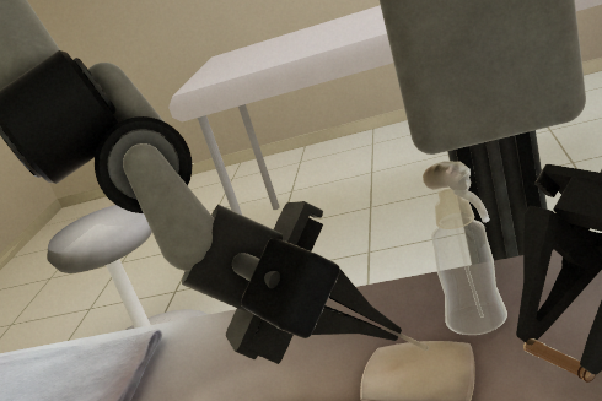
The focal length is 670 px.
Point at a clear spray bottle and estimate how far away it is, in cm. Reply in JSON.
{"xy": [462, 239], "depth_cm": 50.8}
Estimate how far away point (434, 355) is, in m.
0.521
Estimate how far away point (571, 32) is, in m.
0.617
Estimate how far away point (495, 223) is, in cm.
85.1
